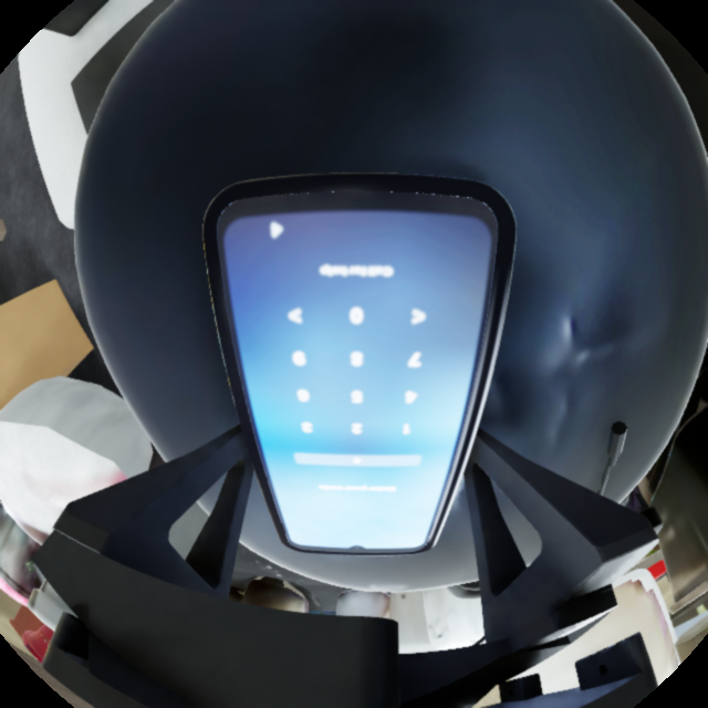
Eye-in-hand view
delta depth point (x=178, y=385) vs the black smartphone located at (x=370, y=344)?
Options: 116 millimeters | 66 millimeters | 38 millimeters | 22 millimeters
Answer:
38 millimeters
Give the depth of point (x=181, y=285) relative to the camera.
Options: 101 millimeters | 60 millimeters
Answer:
101 millimeters
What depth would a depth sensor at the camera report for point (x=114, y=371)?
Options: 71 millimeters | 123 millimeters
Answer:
123 millimeters
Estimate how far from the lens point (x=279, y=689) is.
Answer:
22 millimeters
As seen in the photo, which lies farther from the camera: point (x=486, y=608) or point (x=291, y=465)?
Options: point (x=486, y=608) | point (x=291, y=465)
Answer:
point (x=291, y=465)
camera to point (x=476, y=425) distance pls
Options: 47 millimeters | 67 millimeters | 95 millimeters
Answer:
95 millimeters
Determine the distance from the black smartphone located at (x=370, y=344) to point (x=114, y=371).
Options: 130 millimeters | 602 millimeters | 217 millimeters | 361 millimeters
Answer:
130 millimeters
